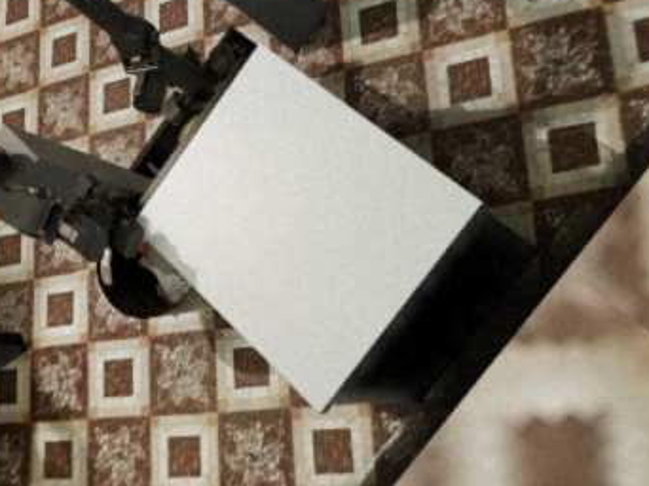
**what depth is the spot at (107, 149) at**
~7.5 feet

**The spot at (131, 416) or the spot at (27, 175): which one is nearer the camera?**
the spot at (27, 175)

**Distance of the spot at (441, 376) from the lens?**
~6.0 feet

